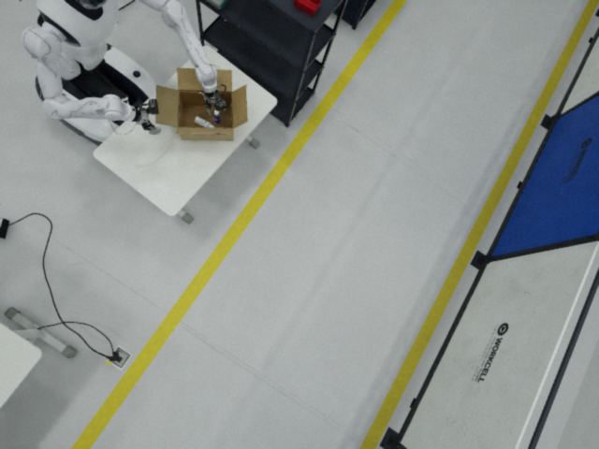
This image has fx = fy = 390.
Distance of the desk near (13, 354) from camera < 0.88 meters?
(1) No
(2) Yes
(1)
What depth would a depth sensor at the camera report for the spot at (106, 322)?
(1) 1.6 meters
(2) 2.6 meters
(2)
Taking 1 meter as the threshold, is the spot at (206, 59) beyond it from the camera?
(1) No
(2) Yes
(2)
What is the depth value of the spot at (182, 236)?
(1) 2.8 meters
(2) 5.0 meters
(1)
Along the viewing direction, how far away is the spot at (232, 402)?
(1) 5.4 meters
(2) 2.6 meters
(2)
From where the camera sits, does the spot at (415, 255) lie nearer than the spot at (42, 243)?
(1) Yes
(2) No
(2)
